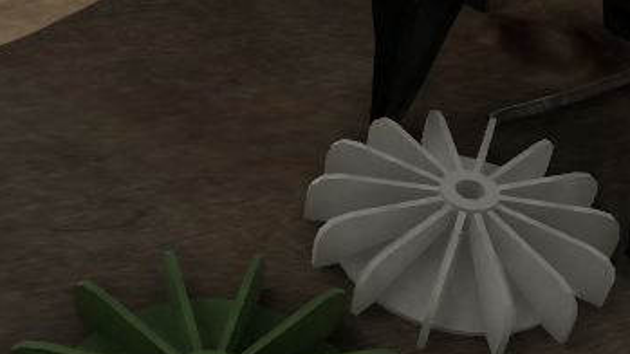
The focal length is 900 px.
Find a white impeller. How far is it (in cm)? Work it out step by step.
Position in the image: (466, 266)
Opposite edges: (305, 210), (611, 255)
Apparent size = √((611 - 305)² + (255 - 210)²) = 309 px
Physical size ≈ 10.1 cm
Depth = focal length × physical size / apparent size = 900 × 10.1 / 309 = 29.4 cm
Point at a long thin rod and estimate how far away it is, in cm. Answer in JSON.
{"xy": [517, 111], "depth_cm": 35.8}
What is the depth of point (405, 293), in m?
0.283
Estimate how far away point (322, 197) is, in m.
0.301
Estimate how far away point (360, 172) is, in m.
0.313
